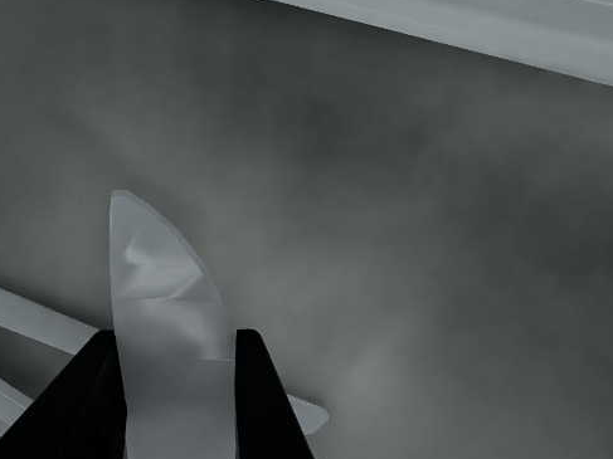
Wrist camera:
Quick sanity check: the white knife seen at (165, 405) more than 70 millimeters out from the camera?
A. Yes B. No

A

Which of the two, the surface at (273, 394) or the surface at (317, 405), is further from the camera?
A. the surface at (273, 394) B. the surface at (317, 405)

B

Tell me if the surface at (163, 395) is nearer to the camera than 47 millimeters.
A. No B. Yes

A

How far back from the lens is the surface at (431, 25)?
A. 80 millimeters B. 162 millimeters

A

